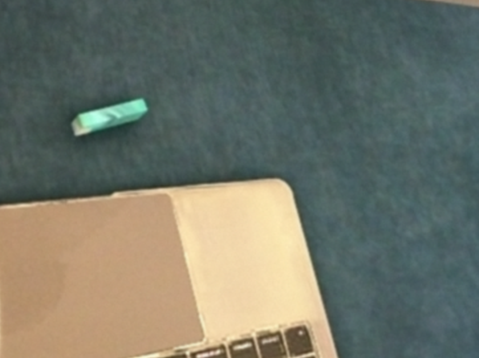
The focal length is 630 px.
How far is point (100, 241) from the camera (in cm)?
33.1
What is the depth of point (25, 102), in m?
0.347
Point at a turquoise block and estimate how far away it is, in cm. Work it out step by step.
Pixel: (100, 122)
Edges: (71, 126), (145, 107)
Apparent size = √((145 - 71)² + (126 - 107)²) = 76 px
True size ≈ 4.4 cm
Distance from the camera = focal length · true size / apparent size = 630 · 4.4 / 76 = 36.5 cm
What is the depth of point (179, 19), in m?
0.413
